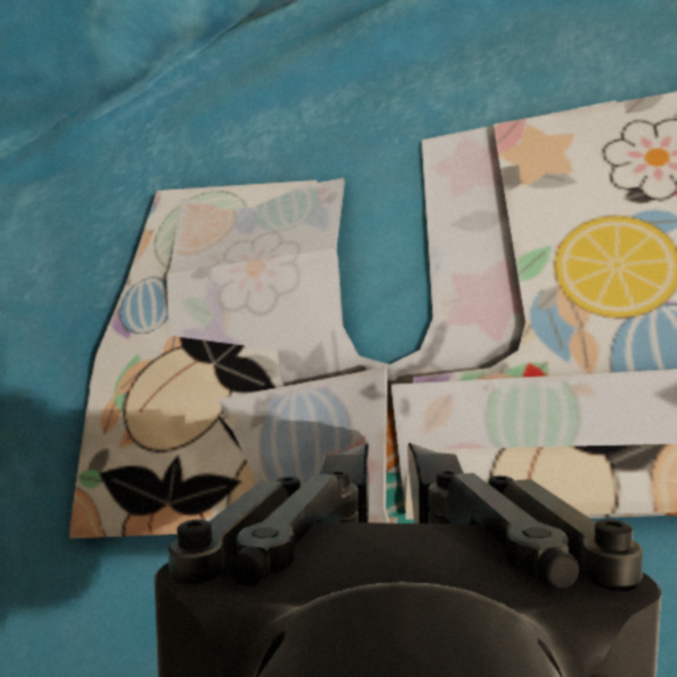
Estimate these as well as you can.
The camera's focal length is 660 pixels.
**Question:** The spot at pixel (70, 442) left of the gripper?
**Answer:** yes

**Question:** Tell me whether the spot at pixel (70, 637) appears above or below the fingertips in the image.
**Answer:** In the image, the spot at pixel (70, 637) is below the fingertips.

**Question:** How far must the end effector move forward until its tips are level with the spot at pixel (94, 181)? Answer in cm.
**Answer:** That'd be 17.1 centimeters.

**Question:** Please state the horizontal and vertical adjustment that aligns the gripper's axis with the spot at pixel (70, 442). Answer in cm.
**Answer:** Move the gripper 15.8 centimeters to the left and 2.4 centimeters down.

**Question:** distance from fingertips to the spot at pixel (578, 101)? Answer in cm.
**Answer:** Approximately 20.7 centimeters.

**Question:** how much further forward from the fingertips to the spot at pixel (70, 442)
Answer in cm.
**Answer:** 8.5 centimeters in the pointing direction.

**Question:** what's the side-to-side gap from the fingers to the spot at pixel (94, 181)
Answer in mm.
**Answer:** Just about 175 millimeters to the left.

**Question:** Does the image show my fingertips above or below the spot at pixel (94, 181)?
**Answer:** The fingertips appear below the spot at pixel (94, 181) in the image.

